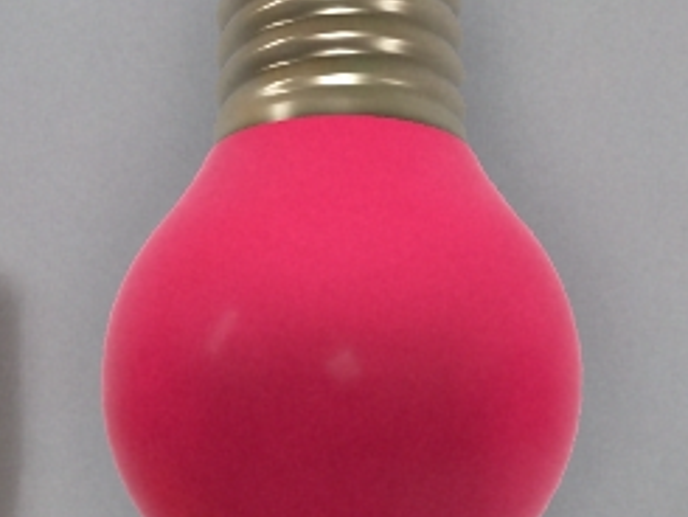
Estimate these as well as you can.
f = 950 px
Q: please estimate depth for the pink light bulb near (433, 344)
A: roughly 68 millimeters
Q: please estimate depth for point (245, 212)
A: roughly 74 millimeters
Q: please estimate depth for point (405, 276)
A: roughly 69 millimeters
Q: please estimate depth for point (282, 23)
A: roughly 85 millimeters
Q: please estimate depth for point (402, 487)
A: roughly 68 millimeters
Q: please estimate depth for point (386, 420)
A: roughly 67 millimeters
